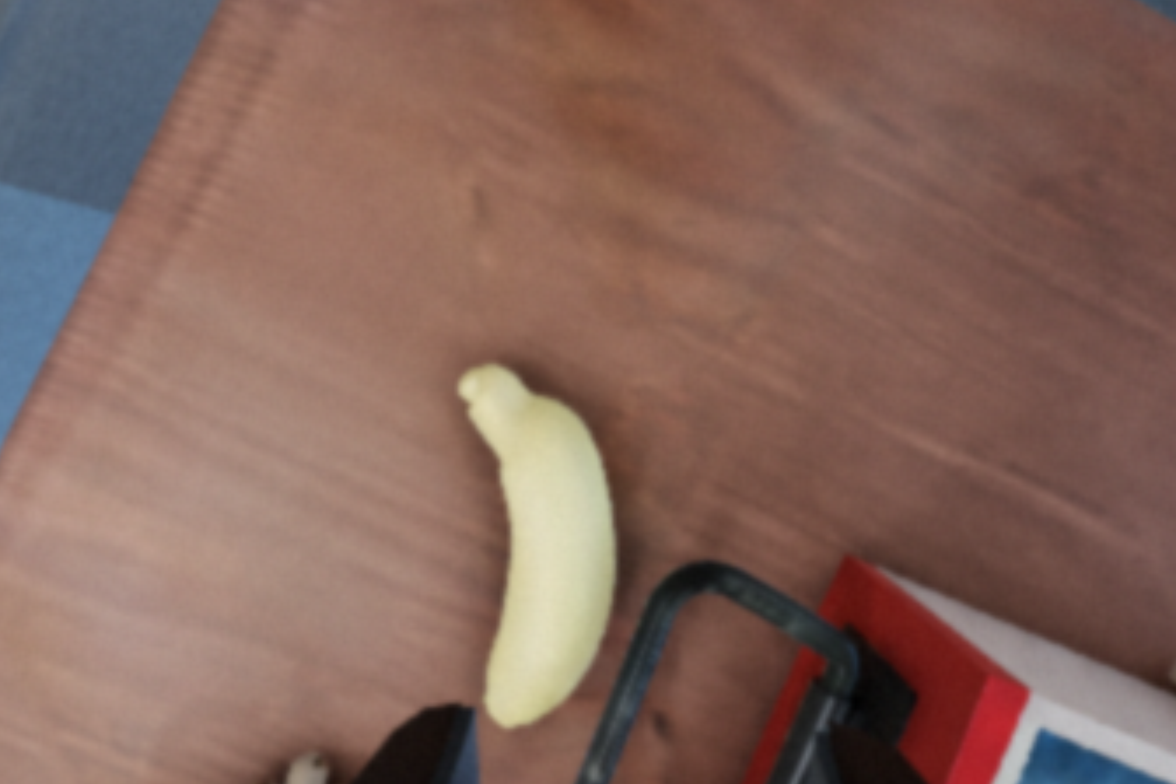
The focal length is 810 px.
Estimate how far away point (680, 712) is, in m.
0.247
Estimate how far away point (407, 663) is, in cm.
23.9
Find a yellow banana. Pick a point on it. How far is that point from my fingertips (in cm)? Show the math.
Where the fingertips would meet: pixel (641, 760), depth ≈ 13.1 cm
Yellow banana: pixel (530, 680), depth ≈ 21.4 cm
Ahead = object depth - fingertip depth = 21.4 - 13.1 = 8.3 cm
Right of the fingertips ≈ -2.9 cm
Down from the fingertips ≈ 2.2 cm
Straight-line distance = √(ahead² + right² + down²) = √(8.3² + (-2.9)² + 2.2²) = 9.1 cm
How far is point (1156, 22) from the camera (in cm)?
25.5
